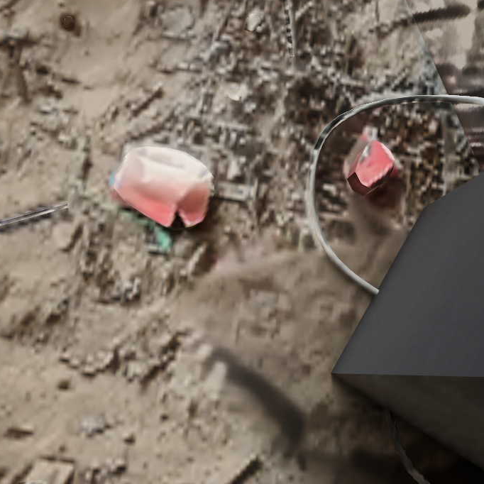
(1) Edge to edge, how wide is the pink white chunk @ (x=163, y=172)? Round it.
Solution: The breadth of the pink white chunk @ (x=163, y=172) is about 7cm.
(2) Edge to edge, how wide is the pinkish-red scrap @ (x=367, y=165)? Round it.
Solution: The breadth of the pinkish-red scrap @ (x=367, y=165) is about 4cm.
